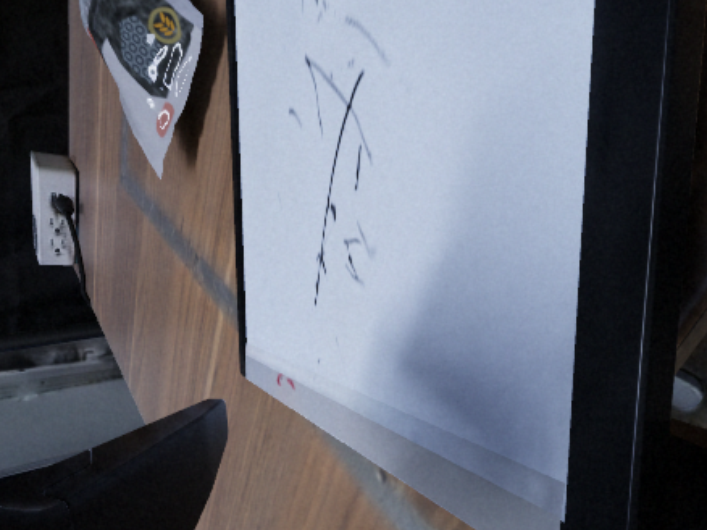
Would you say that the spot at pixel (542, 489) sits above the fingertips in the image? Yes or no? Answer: No
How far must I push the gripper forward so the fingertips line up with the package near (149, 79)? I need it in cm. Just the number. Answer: 20.0
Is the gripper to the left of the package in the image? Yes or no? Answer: No
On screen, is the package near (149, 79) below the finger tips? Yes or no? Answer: No
